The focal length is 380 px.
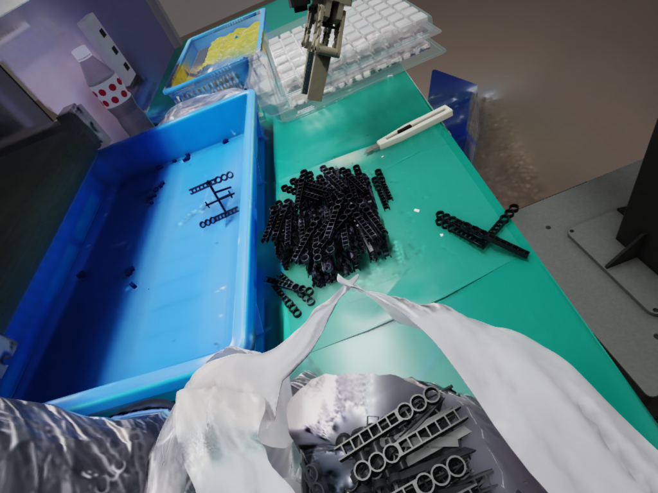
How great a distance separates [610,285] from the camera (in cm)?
78.4

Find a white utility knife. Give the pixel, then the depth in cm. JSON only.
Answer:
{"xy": [444, 111], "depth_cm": 55.7}

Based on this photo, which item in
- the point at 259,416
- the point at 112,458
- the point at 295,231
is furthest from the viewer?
the point at 295,231

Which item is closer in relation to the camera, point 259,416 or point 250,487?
point 250,487

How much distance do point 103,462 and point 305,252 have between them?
25.4 cm

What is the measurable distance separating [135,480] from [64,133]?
611 millimetres

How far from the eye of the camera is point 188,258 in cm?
53.6

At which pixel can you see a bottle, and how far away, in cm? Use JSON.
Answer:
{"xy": [112, 97], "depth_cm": 78.3}

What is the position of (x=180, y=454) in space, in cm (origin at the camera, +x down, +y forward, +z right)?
(15.6, 28.2, -11.1)

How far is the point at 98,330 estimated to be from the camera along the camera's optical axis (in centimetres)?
49.8

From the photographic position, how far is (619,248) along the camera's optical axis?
2.690ft

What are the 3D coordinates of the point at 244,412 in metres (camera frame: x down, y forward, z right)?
(0.087, 0.198, -0.044)

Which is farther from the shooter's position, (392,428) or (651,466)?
(392,428)

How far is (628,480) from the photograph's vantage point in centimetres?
14.0

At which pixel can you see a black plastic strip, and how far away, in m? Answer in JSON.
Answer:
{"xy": [208, 185], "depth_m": 0.573}

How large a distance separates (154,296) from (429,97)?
1436mm

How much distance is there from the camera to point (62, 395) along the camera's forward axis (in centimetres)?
44.5

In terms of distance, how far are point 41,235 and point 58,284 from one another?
11.8 cm

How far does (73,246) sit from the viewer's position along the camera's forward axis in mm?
641

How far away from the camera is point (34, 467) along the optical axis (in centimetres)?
22.3
